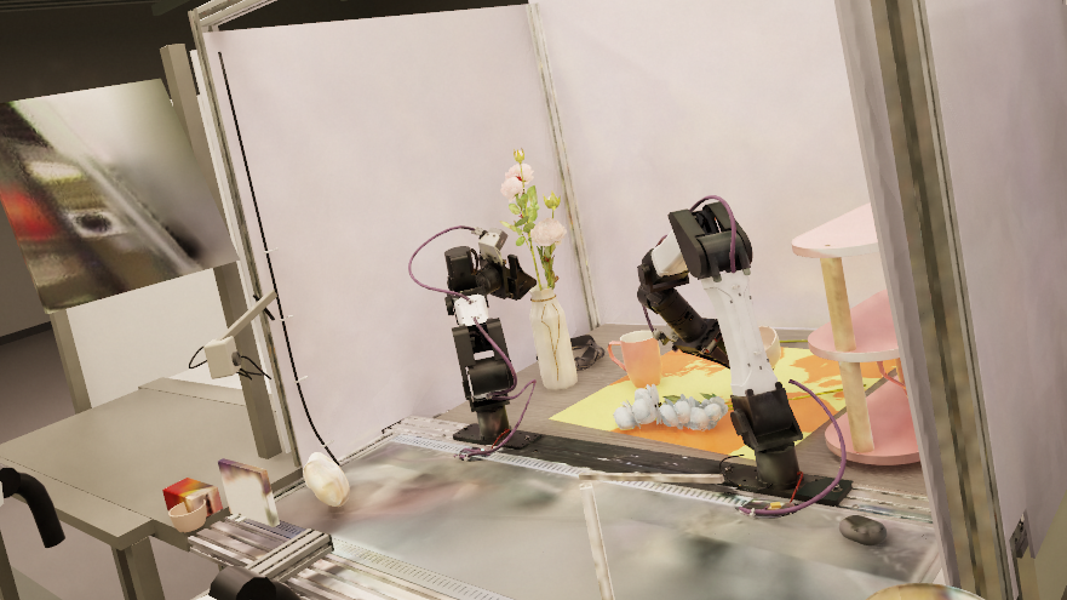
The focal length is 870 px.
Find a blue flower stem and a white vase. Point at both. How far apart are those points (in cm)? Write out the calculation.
Blue flower stem: at (693, 411), depth: about 164.3 cm
White vase: at (551, 360), depth: about 202.3 cm
Gap across the image: about 22.3 cm
Depth gap = 202.3 - 164.3 = 38.0 cm
Straight-line distance = sqrt(gap across the image^2 + depth gap^2) = sqrt(22.3^2 + 38.0^2) = 44.1 cm
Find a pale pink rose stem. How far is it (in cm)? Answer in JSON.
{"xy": [548, 236], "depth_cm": 190.7}
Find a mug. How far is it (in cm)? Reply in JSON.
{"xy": [637, 342], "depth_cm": 189.7}
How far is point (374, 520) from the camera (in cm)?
155.7
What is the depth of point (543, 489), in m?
1.543
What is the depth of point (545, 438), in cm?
176.2
